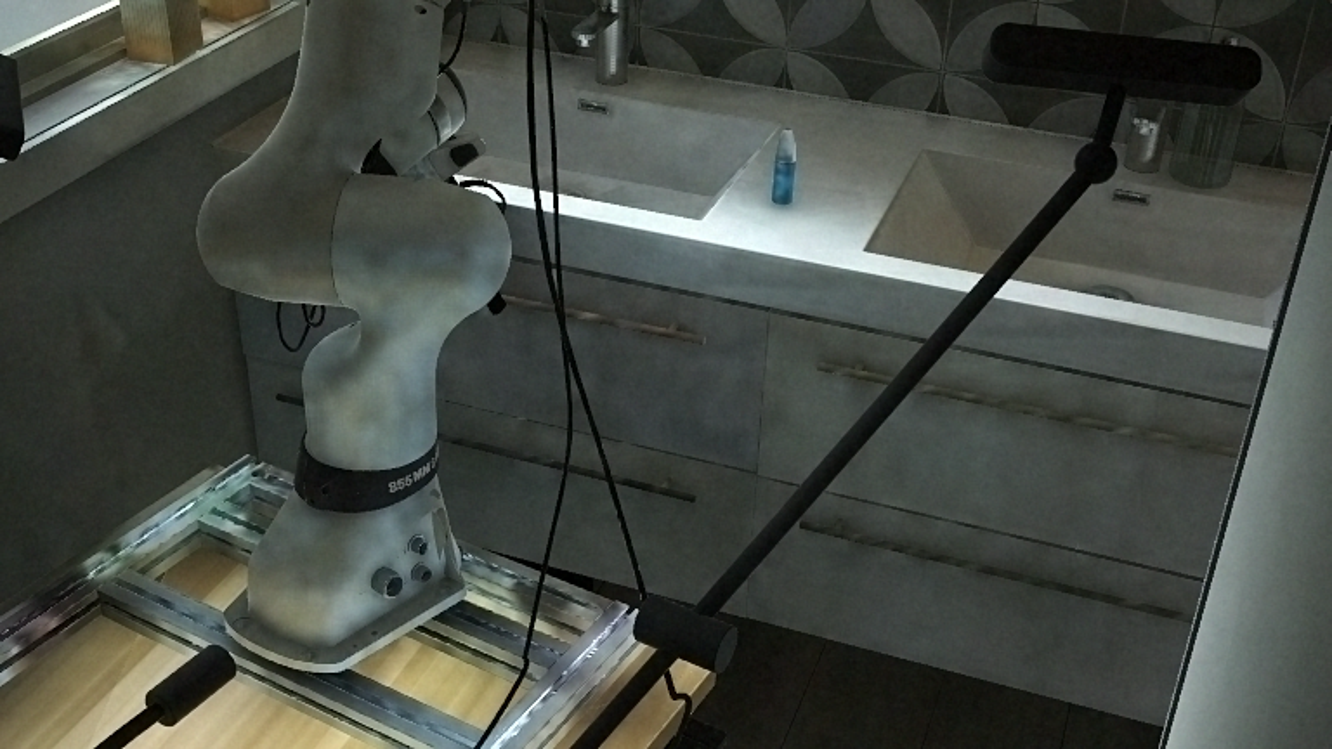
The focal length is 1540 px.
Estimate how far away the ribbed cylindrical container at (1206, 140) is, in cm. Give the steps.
Physical size ~ 7.7 cm
Opposite edges: (1176, 134), (1238, 147)
Apparent size = sqrt((1238 - 1176)**2 + (147 - 134)**2) = 63 px
Distance from the camera = focal length * physical size / apparent size = 1540 * 7.7 / 63 = 188.2 cm
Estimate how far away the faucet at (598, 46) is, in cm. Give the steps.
Physical size ~ 11.1 cm
Opposite edges: (598, 83), (600, 7)
Apparent size = sqrt((600 - 598)**2 + (83 - 7)**2) = 76 px
Distance from the camera = focal length * physical size / apparent size = 1540 * 11.1 / 76 = 224.9 cm
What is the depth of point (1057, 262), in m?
2.045
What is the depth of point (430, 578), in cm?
138.6
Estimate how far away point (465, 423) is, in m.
2.062
